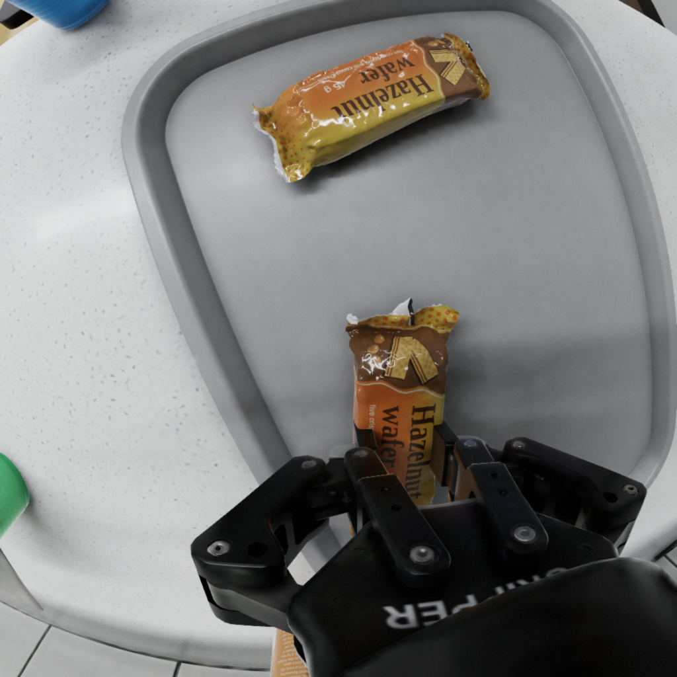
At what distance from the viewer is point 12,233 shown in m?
0.155

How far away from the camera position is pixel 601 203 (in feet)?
0.552

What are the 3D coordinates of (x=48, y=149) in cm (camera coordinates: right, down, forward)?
(-18.9, -12.3, 14.7)

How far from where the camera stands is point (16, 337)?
168 mm

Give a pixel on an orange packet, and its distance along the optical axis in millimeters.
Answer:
(339, 106), 130 millimeters

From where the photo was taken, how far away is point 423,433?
14.5 centimetres

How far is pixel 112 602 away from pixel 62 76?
0.442 meters

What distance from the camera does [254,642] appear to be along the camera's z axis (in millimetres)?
227

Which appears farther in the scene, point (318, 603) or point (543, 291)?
point (543, 291)

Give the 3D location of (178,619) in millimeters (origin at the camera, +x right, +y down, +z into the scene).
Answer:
(-144, 253, 219)

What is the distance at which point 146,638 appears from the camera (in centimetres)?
22.8

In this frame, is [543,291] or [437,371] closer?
[437,371]

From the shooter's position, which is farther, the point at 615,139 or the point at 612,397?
the point at 612,397

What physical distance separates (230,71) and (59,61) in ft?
0.487

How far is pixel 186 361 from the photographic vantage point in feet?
0.582

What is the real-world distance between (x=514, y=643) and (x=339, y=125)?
16.7 centimetres

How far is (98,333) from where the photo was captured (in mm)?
172

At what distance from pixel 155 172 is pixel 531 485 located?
0.730ft
